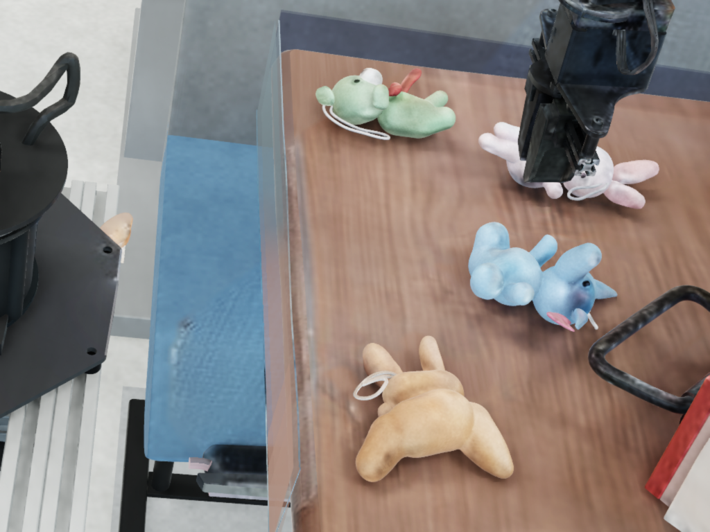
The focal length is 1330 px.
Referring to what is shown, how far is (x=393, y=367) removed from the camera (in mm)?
665

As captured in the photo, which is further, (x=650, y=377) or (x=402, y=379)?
(x=650, y=377)

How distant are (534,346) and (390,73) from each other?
9.82 inches

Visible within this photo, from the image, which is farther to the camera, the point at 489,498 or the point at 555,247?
the point at 555,247

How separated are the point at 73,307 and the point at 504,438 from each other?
22.3cm

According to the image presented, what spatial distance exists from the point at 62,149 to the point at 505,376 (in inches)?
10.24

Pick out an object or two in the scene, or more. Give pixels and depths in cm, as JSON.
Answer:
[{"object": "red drawer", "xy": [670, 462], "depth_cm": 64.5}, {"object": "green stuffed toy", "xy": [363, 95], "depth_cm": 81.2}, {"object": "orange stuffed toy", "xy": [417, 419], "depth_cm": 62.9}, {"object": "blue stuffed elephant toy", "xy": [509, 274], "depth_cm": 71.8}]

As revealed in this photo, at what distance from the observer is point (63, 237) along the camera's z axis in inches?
26.19

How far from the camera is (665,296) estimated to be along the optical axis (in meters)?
0.706

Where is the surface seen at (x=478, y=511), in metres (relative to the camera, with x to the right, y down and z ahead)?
(0.058, 0.117, 0.632)

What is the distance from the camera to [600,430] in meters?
0.687

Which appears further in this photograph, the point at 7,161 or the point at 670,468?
the point at 670,468

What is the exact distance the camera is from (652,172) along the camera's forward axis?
0.834 m

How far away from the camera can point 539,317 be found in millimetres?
741

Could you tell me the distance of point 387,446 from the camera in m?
0.625

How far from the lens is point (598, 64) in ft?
2.077

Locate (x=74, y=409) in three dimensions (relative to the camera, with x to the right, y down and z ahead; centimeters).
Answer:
(-12.9, 6.6, 61.0)

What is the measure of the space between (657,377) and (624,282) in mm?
74
